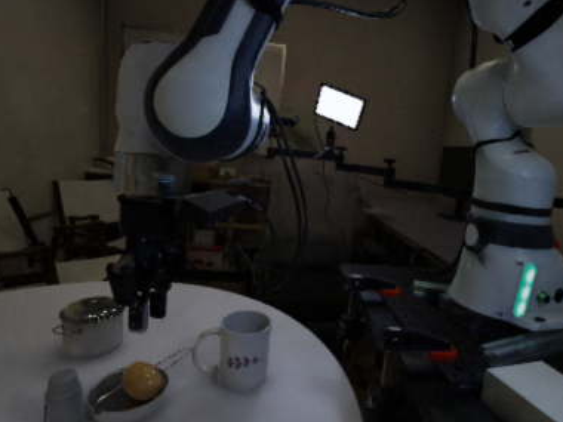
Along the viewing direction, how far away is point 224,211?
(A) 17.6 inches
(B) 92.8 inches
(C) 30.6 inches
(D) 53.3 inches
A
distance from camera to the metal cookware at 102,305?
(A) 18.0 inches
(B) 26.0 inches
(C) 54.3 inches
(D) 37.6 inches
B
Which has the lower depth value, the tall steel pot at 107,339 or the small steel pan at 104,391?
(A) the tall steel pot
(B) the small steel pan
B
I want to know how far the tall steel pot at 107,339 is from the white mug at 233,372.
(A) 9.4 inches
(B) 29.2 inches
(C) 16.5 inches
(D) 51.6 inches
A
